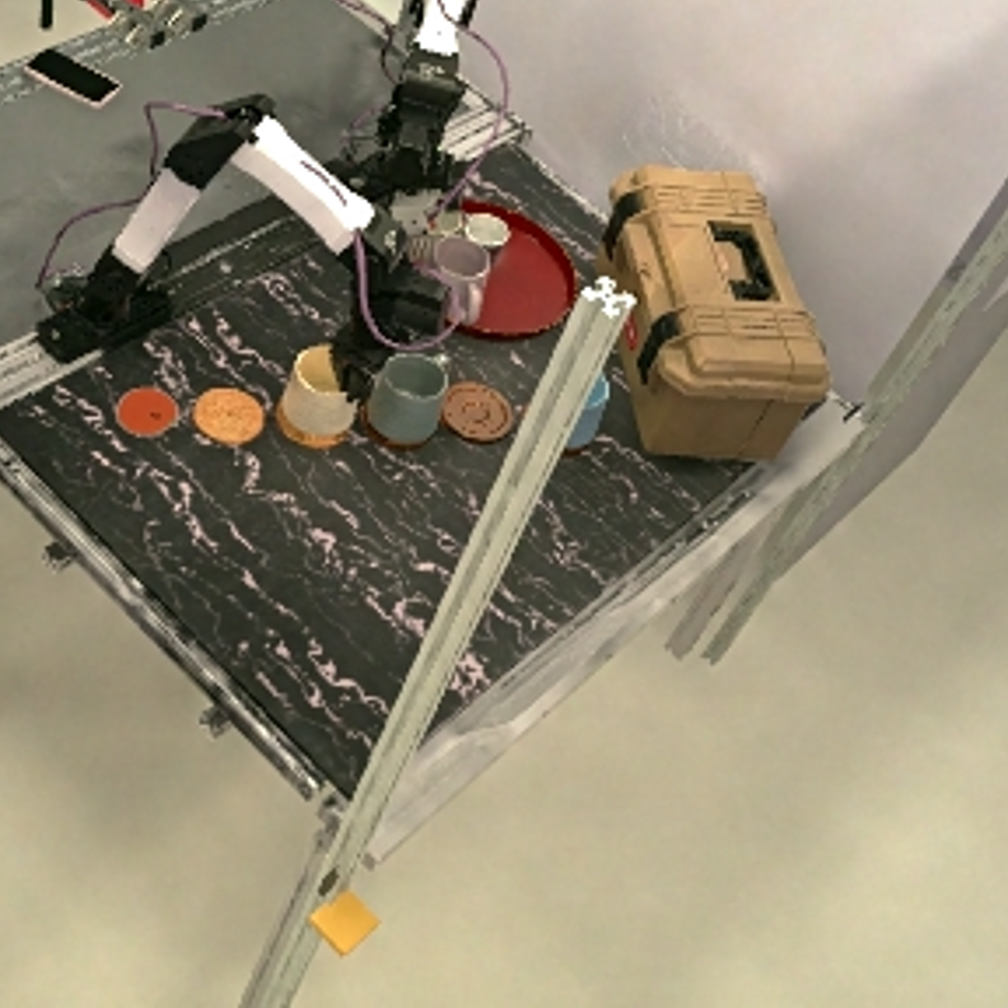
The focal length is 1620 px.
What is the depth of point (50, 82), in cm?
263.8
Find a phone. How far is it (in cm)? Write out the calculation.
Location: (82, 78)
Opposite edges: (31, 57), (111, 97)
Apparent span = √((111 - 31)² + (97 - 57)²) = 89 px
True span ≈ 15.3 cm
Distance = focal length × true span / apparent span = 1620 × 15.3 / 89 = 278.5 cm
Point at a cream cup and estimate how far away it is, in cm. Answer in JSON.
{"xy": [316, 383], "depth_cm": 229.3}
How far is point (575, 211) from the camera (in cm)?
272.2
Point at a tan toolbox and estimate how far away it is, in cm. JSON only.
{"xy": [740, 383], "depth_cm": 223.4}
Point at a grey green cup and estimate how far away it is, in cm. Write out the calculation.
Location: (407, 421)
Opposite edges: (398, 440), (415, 354)
Apparent span = √((415 - 398)² + (440 - 354)²) = 88 px
True span ≈ 12.8 cm
Distance = focal length × true span / apparent span = 1620 × 12.8 / 88 = 235.6 cm
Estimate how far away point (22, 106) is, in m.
2.60
